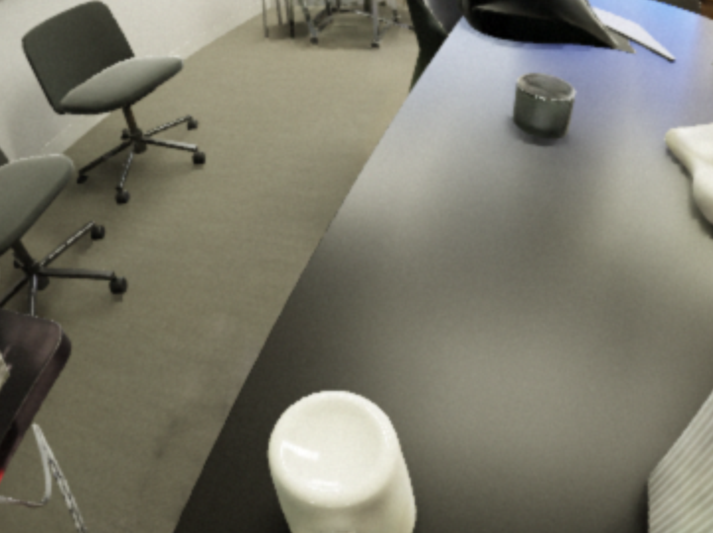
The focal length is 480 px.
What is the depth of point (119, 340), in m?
1.315
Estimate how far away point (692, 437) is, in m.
0.224
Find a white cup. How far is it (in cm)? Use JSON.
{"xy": [340, 510], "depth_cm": 19.4}
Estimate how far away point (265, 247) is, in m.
1.528
